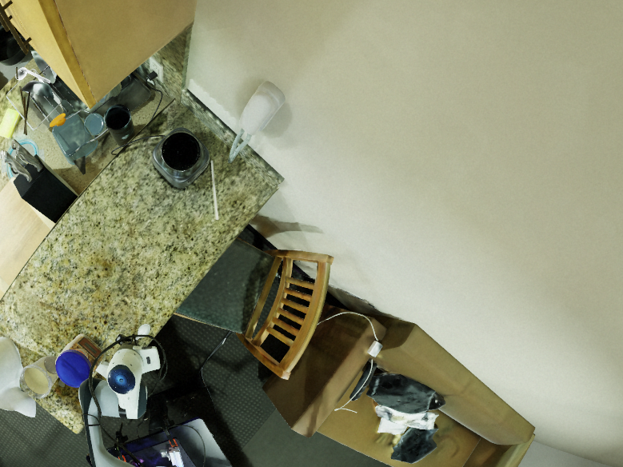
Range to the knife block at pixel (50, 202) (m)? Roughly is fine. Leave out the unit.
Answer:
0.9
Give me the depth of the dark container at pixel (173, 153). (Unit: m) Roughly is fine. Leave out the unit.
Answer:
1.0
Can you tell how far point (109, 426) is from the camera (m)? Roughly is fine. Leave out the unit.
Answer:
1.7
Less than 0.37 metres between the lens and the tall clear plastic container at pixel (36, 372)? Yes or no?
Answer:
No.
